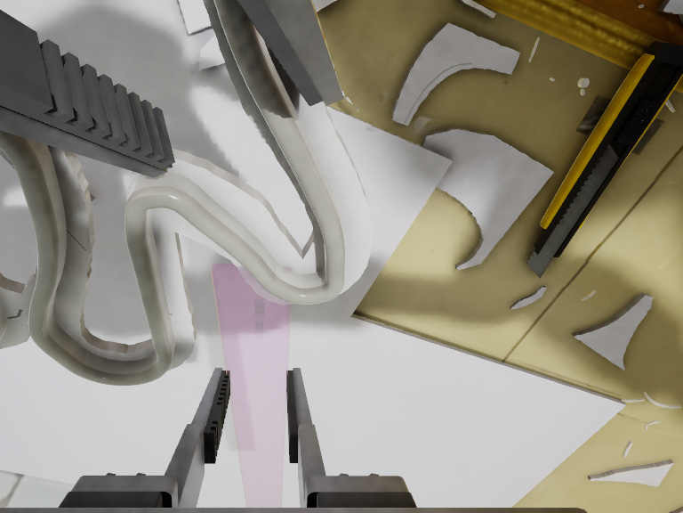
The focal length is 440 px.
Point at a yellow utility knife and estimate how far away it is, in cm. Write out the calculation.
Pixel: (637, 118)
Edges: (586, 141), (621, 165)
Span in the image = sqrt((621 - 586)^2 + (165 - 141)^2) = 42 px
Physical span ≈ 2.9 cm
Depth = focal length * physical span / span in the image = 440 * 2.9 / 42 = 30.4 cm
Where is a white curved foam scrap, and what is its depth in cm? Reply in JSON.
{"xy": [440, 54], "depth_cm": 27.7}
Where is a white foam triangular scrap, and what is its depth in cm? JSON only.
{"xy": [610, 340], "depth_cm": 39.7}
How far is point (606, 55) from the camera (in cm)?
27.9
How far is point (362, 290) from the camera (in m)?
0.365
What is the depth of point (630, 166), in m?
0.319
